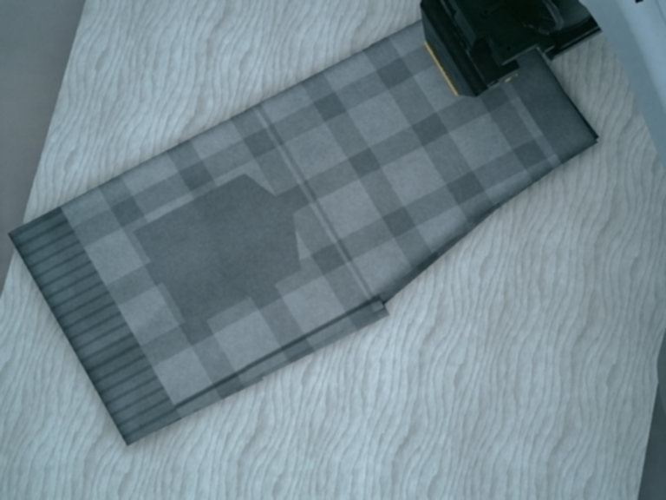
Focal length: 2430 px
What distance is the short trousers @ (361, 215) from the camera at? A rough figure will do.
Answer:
The camera is 1.3 m from the short trousers @ (361, 215).
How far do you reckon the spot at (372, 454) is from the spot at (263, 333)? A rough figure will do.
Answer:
0.1 m
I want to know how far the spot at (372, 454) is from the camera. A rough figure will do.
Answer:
It's about 1.3 m away.
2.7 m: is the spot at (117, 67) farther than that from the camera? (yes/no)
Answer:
no
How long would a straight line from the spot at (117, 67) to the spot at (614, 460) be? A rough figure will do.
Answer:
That's roughly 0.4 m.
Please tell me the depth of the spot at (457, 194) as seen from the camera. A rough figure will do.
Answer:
Maybe 1.3 m.
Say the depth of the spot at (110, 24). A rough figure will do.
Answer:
Around 1.4 m.
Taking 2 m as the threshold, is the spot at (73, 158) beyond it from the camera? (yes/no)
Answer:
no
